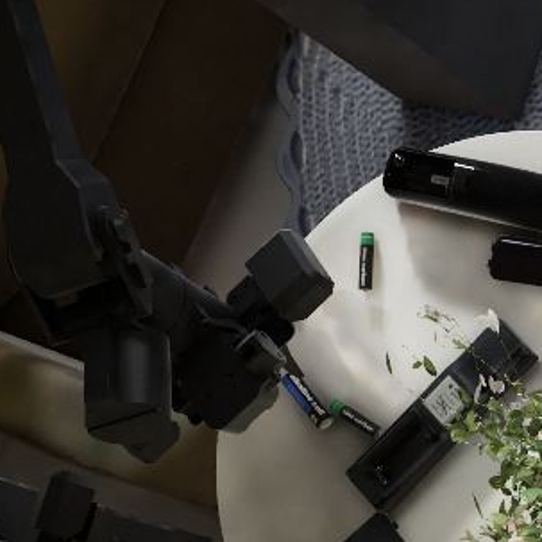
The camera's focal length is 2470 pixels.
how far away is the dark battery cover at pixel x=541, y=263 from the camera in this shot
1.75 m.
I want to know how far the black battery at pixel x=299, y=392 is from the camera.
1.82 m.
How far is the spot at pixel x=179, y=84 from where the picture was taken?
2.45 m.
